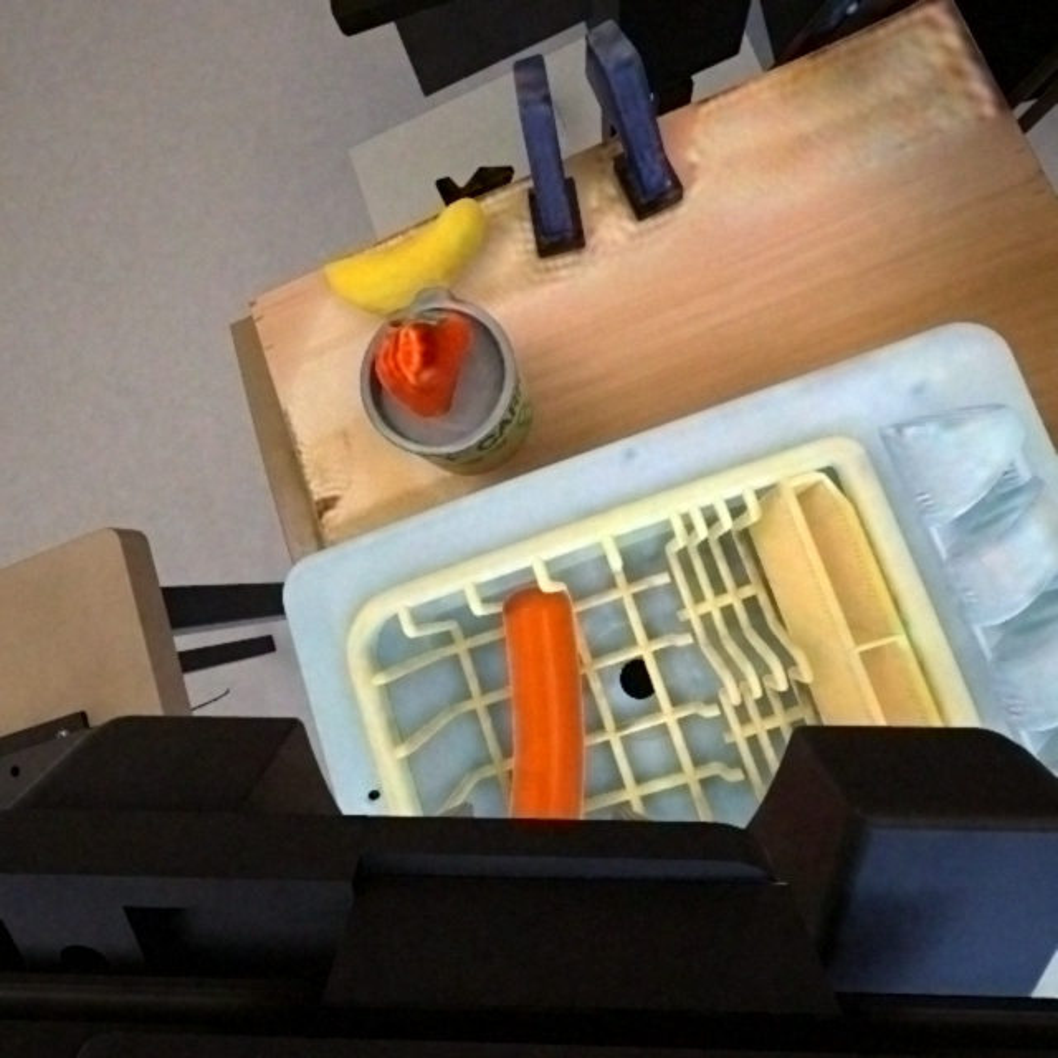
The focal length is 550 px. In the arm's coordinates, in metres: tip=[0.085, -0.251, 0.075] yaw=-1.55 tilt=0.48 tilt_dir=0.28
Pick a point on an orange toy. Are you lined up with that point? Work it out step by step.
Orange toy: pixel (541, 642)
Where the gripper would land: (561, 754)
Error right in the image ≈ -0.007 m
Error up in the image ≈ 0.041 m
Image right, in the arm's axes = (cos(yaw), sin(yaw)) = (cos(-1.55), sin(-1.55)) = (0.021, -1.000)
Image up, in the arm's axes = (-sin(yaw), cos(yaw)) = (1.000, 0.021)
Move = error right · image right + error up · image up = -0.007 · (0.021, -1.000) + 0.041 · (1.000, 0.021) = (0.041, 0.008) m
Target = tip + move = (0.085, -0.251) + (0.041, 0.008) = (0.126, -0.243) m
Distance to move = √(0.041² + 0.008²) = 0.042 m
Lined up (within 0.02 m)? 0.042 ≥ 0.02, so no
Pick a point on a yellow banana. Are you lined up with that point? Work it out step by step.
Yellow banana: pixel (460, 227)
Where the gripper would land: (561, 754)
Error right in the image ≈ -0.054 m
Error up in the image ≈ 0.233 m
Image right, in the arm's axes = (cos(yaw), sin(yaw)) = (cos(-1.55), sin(-1.55)) = (0.021, -1.000)
Image up, in the arm's axes = (-sin(yaw), cos(yaw)) = (1.000, 0.021)
Move = error right · image right + error up · image up = -0.054 · (0.021, -1.000) + 0.233 · (1.000, 0.021) = (0.232, 0.059) m
Target = tip + move = (0.085, -0.251) + (0.232, 0.059) = (0.317, -0.192) m
Distance to move = √(0.232² + 0.059²) = 0.239 m
Lined up (within 0.02 m)? 0.239 ≥ 0.02, so no
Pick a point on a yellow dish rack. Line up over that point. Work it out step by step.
Yellow dish rack: pixel (822, 551)
Where the gripper would land: (561, 754)
Error right in the image ≈ 0.090 m
Error up in the image ≈ 0.075 m
Image right, in the arm's axes = (cos(yaw), sin(yaw)) = (cos(-1.55), sin(-1.55)) = (0.021, -1.000)
Image up, in the arm's axes = (-sin(yaw), cos(yaw)) = (1.000, 0.021)
Move = error right · image right + error up · image up = 0.090 · (0.021, -1.000) + 0.075 · (1.000, 0.021) = (0.077, -0.088) m
Target = tip + move = (0.085, -0.251) + (0.077, -0.088) = (0.162, -0.339) m
Distance to move = √(0.077² + (-0.088)²) = 0.117 m
Already lined up (within 0.02 m)? 0.117 ≥ 0.02, so no
